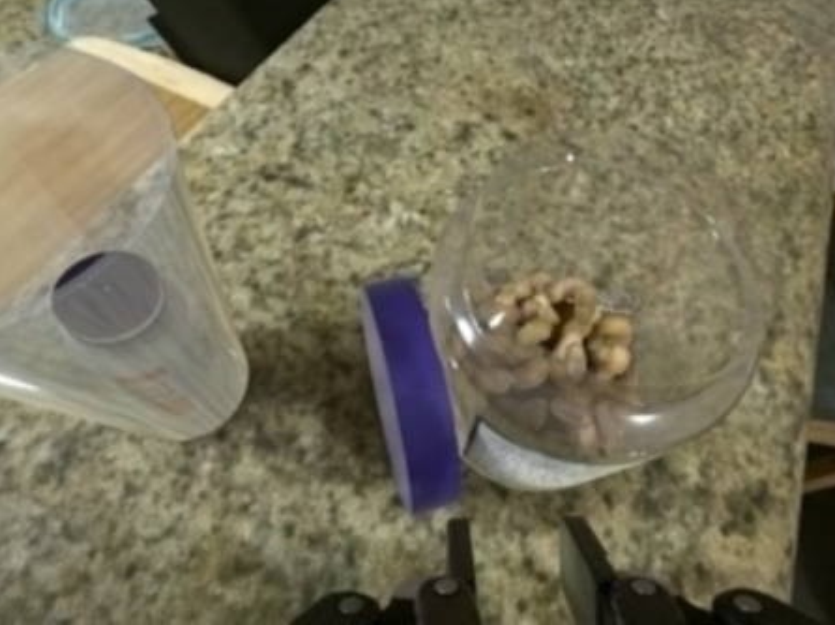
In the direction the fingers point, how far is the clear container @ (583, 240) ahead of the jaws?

The clear container @ (583, 240): 12.7 centimeters.

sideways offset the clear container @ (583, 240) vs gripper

Best guess: 5.4 centimeters right.

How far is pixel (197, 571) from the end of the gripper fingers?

Around 19.5 centimeters to pixel (197, 571).

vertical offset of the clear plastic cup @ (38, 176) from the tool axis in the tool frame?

Estimate: 12.4 centimeters up.

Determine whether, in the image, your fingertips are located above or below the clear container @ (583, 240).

In the image, the fingertips are below the clear container @ (583, 240).

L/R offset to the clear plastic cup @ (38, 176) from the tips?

18.6 centimeters left to line up with the clear plastic cup @ (38, 176).

